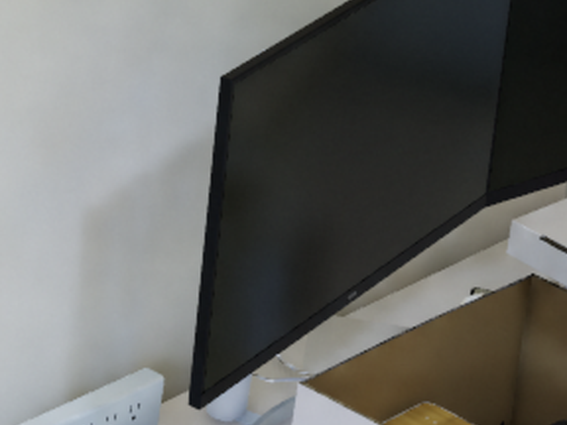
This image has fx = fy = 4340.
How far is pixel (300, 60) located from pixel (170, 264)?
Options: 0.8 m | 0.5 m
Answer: 0.5 m
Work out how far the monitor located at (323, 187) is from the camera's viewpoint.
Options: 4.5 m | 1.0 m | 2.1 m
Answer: 4.5 m
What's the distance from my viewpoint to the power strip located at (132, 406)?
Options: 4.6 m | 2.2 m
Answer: 4.6 m
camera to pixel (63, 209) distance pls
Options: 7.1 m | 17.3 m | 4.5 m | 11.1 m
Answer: 4.5 m
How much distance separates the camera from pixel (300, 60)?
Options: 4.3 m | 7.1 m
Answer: 4.3 m
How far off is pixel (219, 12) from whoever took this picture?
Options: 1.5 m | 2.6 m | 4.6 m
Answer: 4.6 m
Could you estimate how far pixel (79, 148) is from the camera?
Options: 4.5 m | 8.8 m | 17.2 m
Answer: 4.5 m
